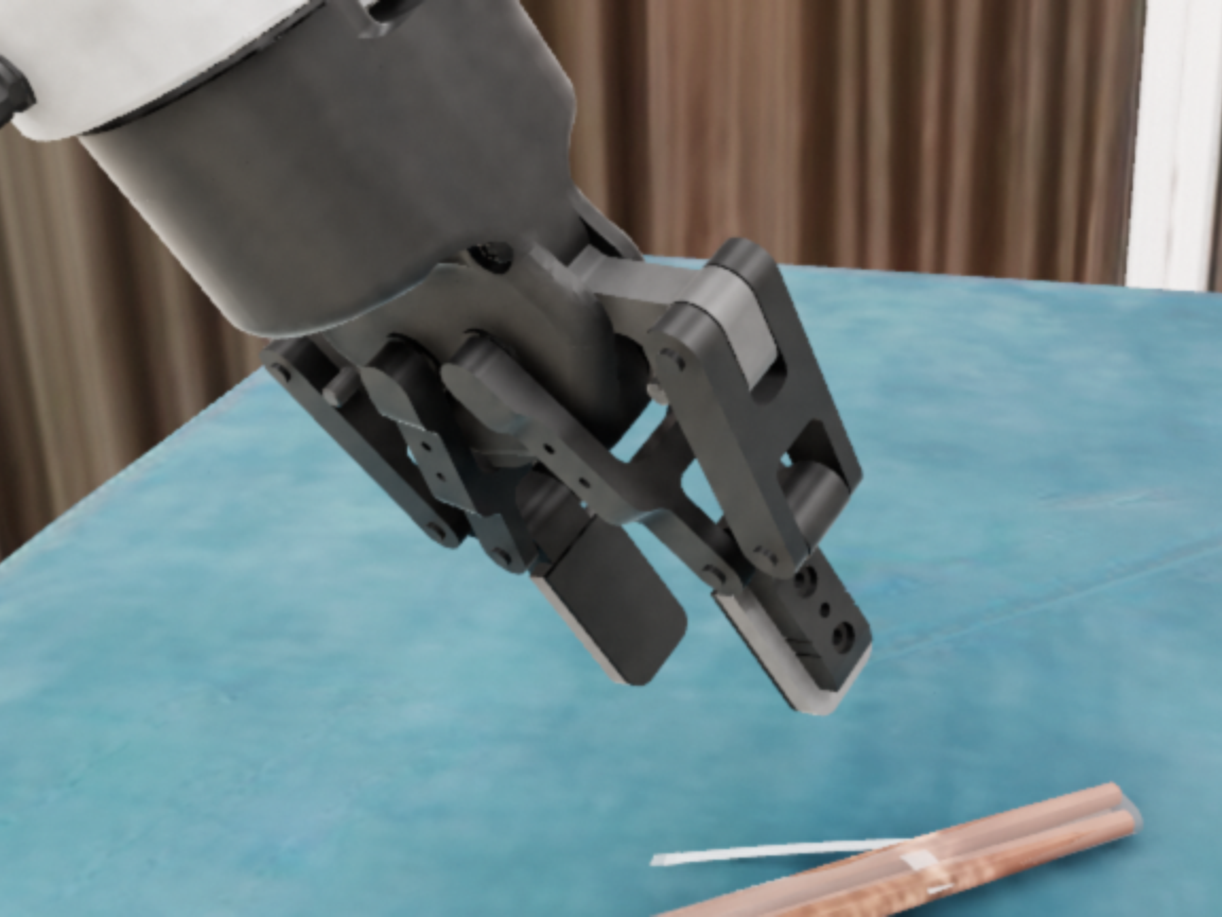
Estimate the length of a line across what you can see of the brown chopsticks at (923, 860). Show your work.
True span ≈ 12.1 cm
Edge pixels: (732, 891), (1143, 826)
Apparent span = √((1143 - 732)² + (891 - 826)²) = 416 px
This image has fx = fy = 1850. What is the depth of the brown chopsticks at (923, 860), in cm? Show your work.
Distance = focal length × true span / apparent span = 1850 × 12.1 / 416 = 53.8 cm
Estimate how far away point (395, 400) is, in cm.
35.0
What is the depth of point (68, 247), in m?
1.138
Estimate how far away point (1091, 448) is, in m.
0.792
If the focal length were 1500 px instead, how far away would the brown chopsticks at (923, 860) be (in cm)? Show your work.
Distance = focal length × true span / apparent span = 1500 × 12.1 / 416 = 43.6 cm
